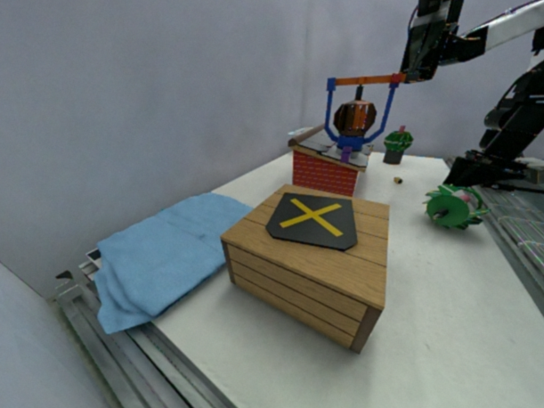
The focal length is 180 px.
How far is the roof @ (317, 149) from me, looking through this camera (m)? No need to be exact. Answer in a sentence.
It's 0.47 metres away.
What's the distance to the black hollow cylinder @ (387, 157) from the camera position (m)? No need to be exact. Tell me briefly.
Estimated at 0.78 metres.
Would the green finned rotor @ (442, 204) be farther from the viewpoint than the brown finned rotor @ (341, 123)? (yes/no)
No
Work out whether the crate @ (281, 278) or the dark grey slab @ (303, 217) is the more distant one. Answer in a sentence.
The dark grey slab is the farther one.
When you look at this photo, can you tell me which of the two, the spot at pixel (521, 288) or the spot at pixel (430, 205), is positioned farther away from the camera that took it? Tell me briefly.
The spot at pixel (430, 205).
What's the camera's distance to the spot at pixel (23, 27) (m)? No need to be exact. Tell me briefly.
Approximately 0.27 metres.
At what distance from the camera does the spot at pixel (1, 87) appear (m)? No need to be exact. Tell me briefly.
Depth: 0.27 metres.
